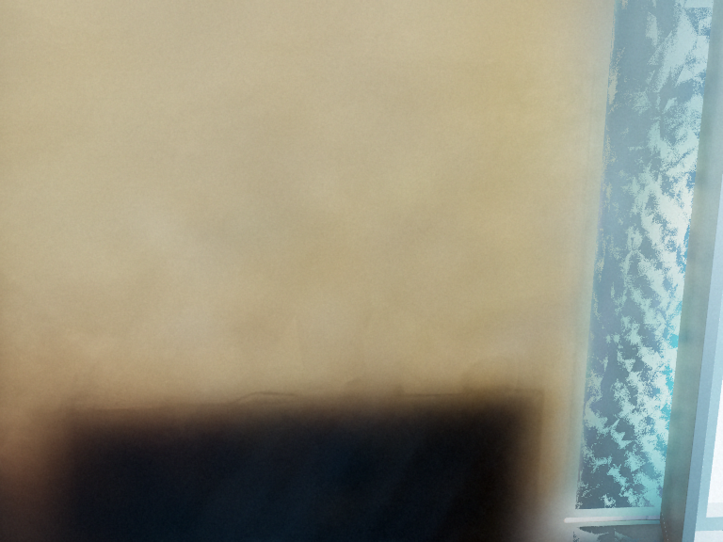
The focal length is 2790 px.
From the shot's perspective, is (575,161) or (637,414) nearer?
(575,161)

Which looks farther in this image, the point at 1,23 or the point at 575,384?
the point at 575,384

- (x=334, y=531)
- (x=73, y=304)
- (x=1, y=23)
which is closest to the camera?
(x=1, y=23)

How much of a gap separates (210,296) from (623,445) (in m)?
0.720

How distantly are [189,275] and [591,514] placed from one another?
81.0cm

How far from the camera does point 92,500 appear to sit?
439.0 centimetres

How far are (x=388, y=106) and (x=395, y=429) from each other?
606 mm

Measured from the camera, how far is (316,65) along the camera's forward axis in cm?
392.5

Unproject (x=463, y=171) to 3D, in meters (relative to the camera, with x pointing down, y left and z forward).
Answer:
(-0.144, -0.148, 4.053)

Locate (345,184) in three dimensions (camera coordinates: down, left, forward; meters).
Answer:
(-0.125, 0.024, 4.053)

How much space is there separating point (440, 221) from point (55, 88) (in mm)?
605

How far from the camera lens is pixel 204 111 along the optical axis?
3.959 m

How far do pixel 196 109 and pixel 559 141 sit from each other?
528 millimetres

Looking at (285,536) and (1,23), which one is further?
(285,536)

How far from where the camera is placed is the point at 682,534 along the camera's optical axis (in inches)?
168.76

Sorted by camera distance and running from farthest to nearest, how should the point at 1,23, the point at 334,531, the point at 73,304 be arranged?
the point at 334,531
the point at 73,304
the point at 1,23

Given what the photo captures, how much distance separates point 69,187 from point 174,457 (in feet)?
1.771

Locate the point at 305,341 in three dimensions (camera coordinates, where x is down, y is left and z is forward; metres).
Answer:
(0.106, 0.085, 4.224)

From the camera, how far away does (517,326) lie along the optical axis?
423.5 cm

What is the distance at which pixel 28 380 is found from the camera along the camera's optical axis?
4.235m

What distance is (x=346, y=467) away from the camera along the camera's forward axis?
438.3 centimetres

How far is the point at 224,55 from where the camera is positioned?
12.811 ft

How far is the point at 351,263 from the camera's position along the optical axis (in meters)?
4.141
